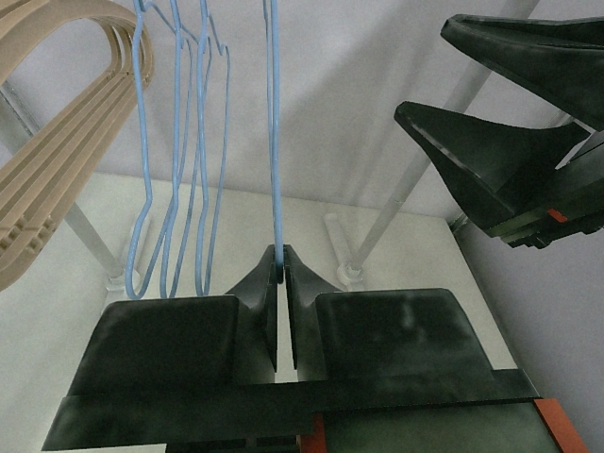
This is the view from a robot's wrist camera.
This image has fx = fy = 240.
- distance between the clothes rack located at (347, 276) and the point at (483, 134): 17.5 inches
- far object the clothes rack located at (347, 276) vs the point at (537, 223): the clothes rack located at (347, 276)
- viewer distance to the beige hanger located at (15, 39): 5.5 inches
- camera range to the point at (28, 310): 16.2 inches
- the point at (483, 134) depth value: 5.5 inches
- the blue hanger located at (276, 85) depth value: 5.3 inches
